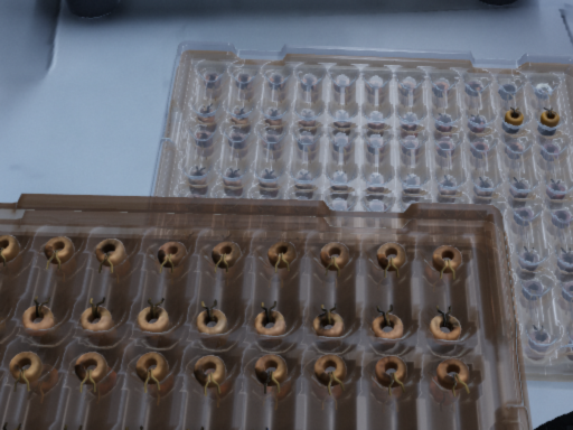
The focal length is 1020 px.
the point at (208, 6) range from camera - 25 in
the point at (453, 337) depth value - 12 in
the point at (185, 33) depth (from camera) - 24 in
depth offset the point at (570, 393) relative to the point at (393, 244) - 5 in
